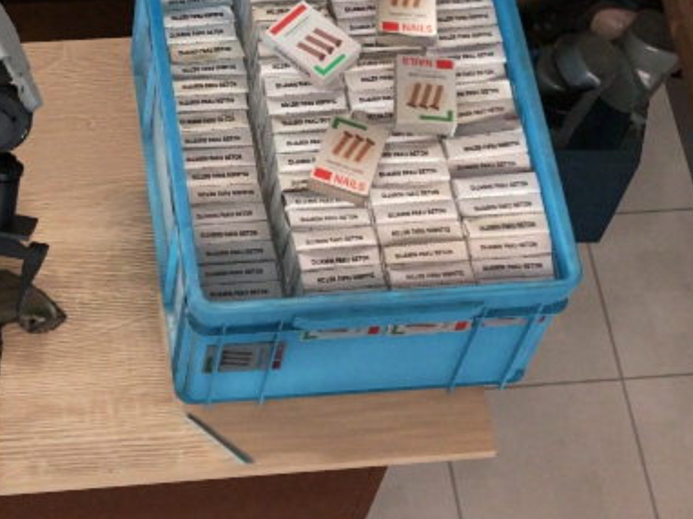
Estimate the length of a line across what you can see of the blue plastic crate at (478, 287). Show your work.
Physical size ≈ 50.0 cm
Opposite edges: (145, 163), (549, 134)
Size in pixels = √((549 - 145)² + (163 - 134)²) = 405 px
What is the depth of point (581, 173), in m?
3.169
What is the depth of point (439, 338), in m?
2.222
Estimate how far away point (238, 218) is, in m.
2.259
